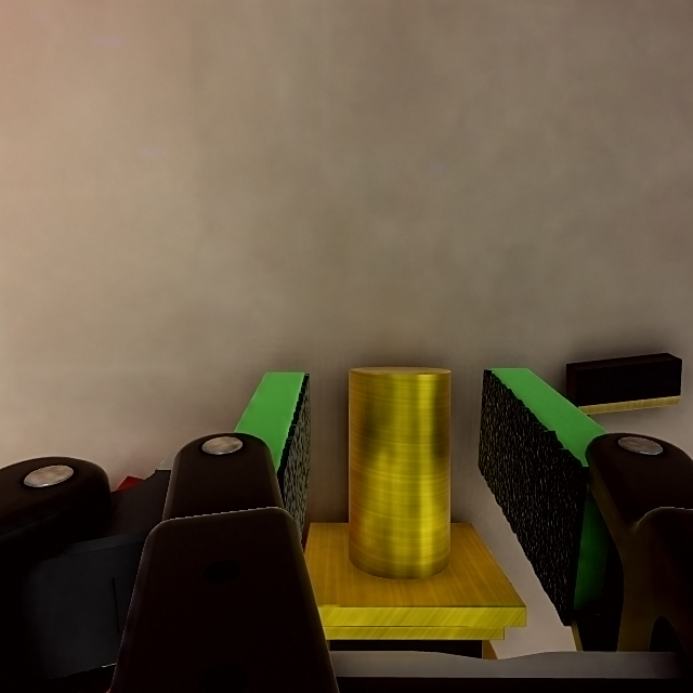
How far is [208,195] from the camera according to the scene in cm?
11.5

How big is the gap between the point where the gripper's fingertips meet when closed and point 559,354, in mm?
44

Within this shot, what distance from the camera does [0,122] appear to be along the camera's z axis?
0.112 m

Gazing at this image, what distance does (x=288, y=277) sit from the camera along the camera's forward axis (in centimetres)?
12.0

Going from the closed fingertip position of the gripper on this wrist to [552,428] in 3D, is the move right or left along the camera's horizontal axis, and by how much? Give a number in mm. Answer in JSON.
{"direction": "right", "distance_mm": 20}

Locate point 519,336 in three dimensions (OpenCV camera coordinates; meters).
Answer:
(0.041, -0.002, 0.123)

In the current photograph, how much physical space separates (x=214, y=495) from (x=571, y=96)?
0.107 m

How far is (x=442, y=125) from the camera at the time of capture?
0.111 m

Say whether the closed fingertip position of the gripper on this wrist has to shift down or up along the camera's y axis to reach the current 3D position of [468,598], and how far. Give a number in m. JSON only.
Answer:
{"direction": "down", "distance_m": 0.031}

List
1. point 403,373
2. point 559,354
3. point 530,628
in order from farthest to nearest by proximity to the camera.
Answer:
point 530,628
point 559,354
point 403,373

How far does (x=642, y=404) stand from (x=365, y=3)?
10.6 cm

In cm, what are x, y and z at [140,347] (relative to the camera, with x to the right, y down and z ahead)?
(-4.9, 0.0, 12.4)

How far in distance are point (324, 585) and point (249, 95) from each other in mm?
101

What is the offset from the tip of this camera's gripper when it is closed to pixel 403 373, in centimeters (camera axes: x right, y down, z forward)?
(0.1, -1.0, -0.8)

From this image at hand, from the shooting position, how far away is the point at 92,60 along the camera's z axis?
0.108m

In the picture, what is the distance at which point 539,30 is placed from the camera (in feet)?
0.350

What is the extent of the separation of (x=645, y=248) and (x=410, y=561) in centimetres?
8.6

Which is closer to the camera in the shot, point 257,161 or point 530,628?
point 257,161

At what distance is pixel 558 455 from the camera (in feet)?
0.232

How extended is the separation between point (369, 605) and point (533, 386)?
5.0 centimetres

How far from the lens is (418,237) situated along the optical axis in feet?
0.386

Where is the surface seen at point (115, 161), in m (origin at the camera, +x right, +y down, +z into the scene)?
(-0.050, -0.040, 0.114)

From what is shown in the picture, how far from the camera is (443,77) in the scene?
4.30 inches

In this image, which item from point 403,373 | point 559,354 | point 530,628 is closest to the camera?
point 403,373

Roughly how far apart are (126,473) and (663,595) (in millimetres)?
124

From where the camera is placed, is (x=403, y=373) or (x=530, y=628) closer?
(x=403, y=373)

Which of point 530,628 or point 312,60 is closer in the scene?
point 312,60
